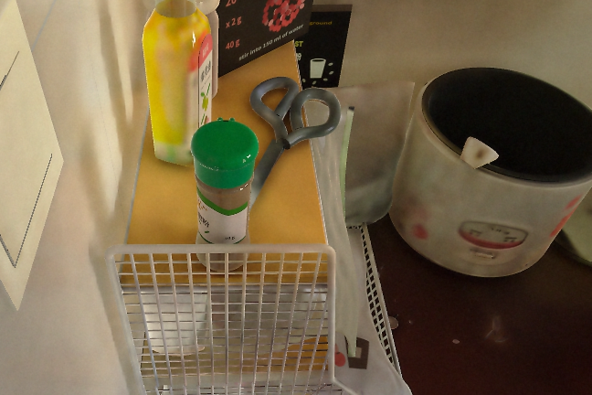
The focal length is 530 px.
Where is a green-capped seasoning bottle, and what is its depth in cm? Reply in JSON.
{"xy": [228, 159], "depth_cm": 30.6}
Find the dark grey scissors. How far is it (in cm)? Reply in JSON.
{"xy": [262, 110], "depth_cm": 50.3}
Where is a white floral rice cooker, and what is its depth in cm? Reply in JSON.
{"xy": [428, 184], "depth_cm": 74.4}
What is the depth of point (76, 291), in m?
0.319
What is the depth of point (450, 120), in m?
0.875
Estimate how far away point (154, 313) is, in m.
0.404
